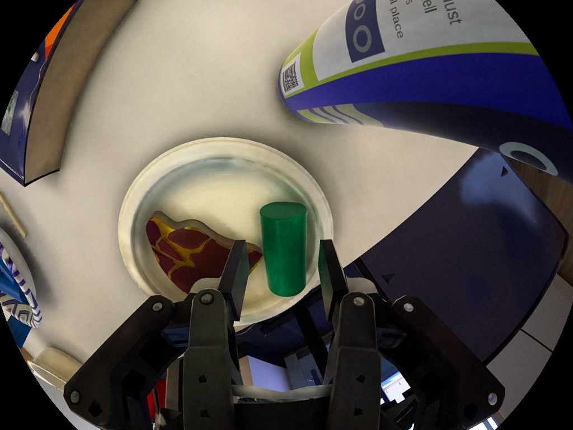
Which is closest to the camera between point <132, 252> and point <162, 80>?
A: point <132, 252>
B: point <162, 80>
B
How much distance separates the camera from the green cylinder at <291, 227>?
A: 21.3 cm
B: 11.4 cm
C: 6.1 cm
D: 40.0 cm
B
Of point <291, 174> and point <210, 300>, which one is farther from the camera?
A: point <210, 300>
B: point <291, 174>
B
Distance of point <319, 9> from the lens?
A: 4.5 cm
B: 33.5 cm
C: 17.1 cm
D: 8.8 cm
D
